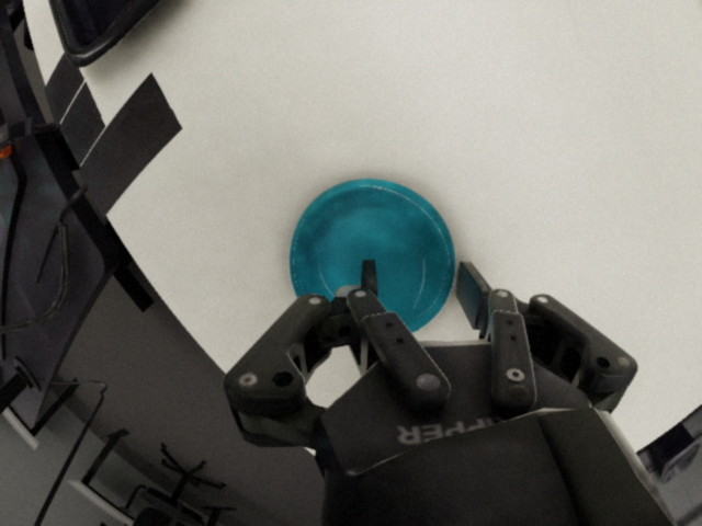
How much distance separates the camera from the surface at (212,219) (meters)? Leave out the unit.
0.183
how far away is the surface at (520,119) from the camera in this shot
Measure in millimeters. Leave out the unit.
140
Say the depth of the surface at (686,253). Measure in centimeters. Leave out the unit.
14.9
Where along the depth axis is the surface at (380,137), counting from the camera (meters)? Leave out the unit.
0.154
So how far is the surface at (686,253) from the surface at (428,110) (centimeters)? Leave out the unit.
25.0
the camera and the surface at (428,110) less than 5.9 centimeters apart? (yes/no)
no
